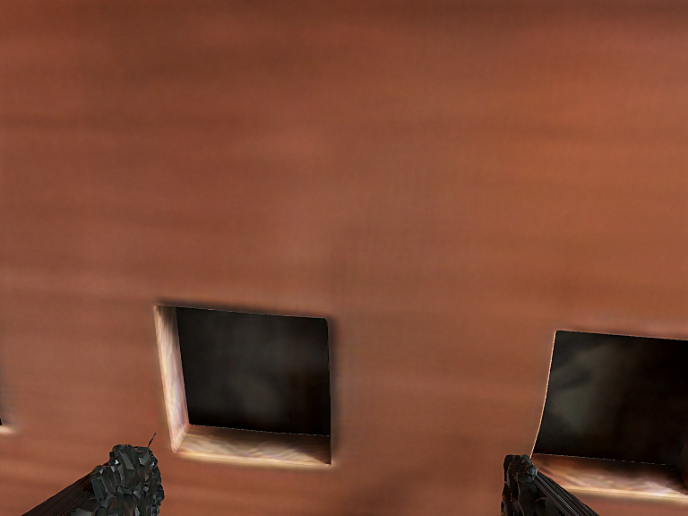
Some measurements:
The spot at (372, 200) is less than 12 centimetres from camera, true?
Yes
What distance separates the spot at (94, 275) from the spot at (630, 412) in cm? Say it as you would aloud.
Twelve centimetres
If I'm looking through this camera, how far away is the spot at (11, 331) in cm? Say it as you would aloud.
Eleven centimetres
